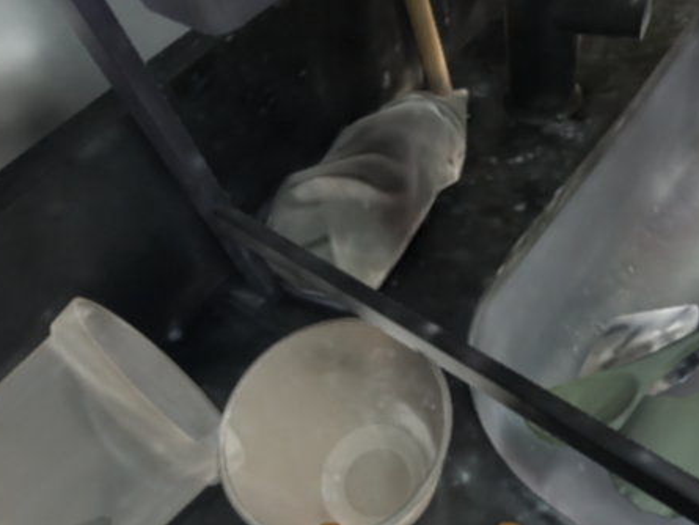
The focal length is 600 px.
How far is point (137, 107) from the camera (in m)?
0.213
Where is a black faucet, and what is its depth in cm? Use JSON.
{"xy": [542, 32], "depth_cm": 31.9}
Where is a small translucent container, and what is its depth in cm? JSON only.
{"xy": [314, 412], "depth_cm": 24.6}
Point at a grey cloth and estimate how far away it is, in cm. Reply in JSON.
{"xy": [377, 153], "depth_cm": 29.8}
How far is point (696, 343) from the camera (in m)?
0.376
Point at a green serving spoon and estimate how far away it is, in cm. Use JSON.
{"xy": [591, 395], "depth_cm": 36.6}
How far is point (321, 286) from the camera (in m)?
0.225
